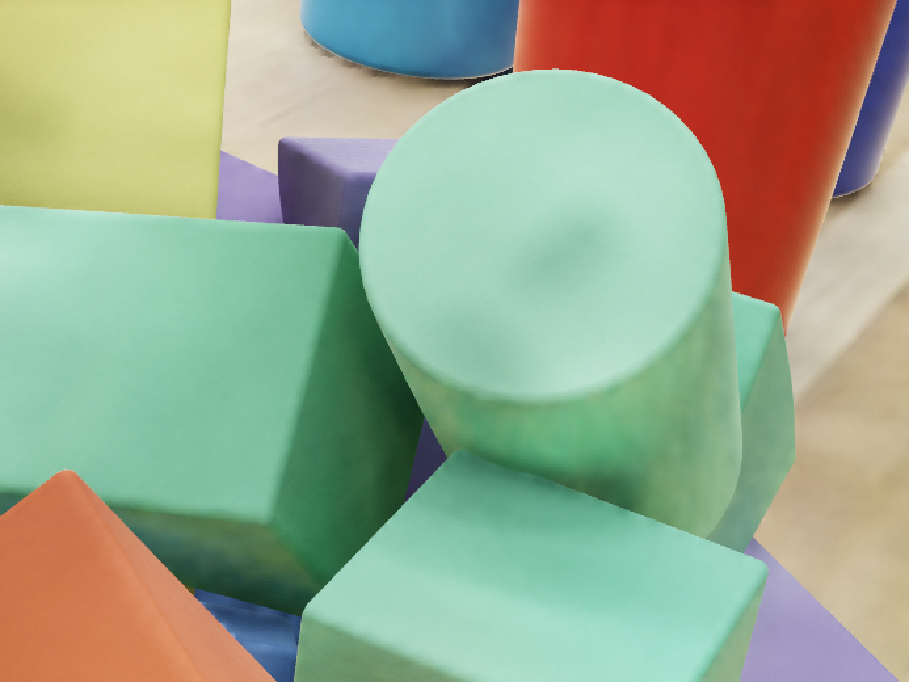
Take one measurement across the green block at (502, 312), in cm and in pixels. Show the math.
Real span ≈ 3.6 cm
Endpoints: (377, 321), (731, 296)
Span in the image = sqrt((731 - 377)^2 + (321 - 296)^2) = 355 px
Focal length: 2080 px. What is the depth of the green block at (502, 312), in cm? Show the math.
Depth = focal length * real span / span in the image = 2080 * 3.6 / 355 = 21.1 cm
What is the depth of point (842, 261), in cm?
51.3
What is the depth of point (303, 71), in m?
0.570
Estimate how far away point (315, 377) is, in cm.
22.5
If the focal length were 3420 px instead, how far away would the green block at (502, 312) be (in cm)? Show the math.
Depth = focal length * real span / span in the image = 3420 * 3.6 / 355 = 34.7 cm
